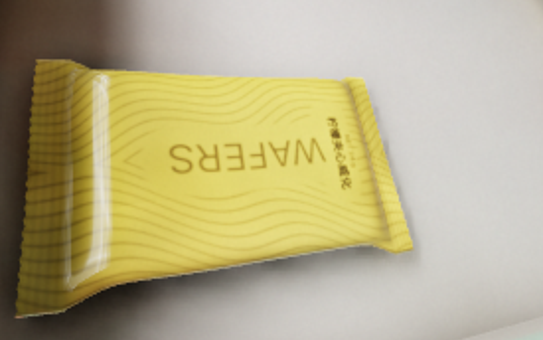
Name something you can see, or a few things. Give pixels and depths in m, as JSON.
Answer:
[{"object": "yellow wavy biscuit packet", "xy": [89, 224], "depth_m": 0.067}]

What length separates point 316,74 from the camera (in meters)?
0.119

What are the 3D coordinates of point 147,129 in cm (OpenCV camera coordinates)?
(-3.2, -1.0, 7.8)

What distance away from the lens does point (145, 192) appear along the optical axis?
71mm

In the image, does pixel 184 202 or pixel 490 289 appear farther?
pixel 490 289

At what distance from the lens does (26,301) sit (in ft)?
0.197

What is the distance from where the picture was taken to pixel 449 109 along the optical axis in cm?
13.2

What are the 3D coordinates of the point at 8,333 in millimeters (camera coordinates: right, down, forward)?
(-58, 36, 65)

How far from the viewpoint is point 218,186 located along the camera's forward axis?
7.8 cm

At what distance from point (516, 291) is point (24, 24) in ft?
0.592

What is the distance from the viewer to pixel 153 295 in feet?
0.250

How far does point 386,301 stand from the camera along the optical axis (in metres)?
0.092

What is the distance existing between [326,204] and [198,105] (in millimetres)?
44

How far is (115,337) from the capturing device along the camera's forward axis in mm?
71

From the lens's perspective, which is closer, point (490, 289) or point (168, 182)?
point (168, 182)

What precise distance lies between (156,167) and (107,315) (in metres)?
0.037

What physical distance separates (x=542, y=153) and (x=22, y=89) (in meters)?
0.193
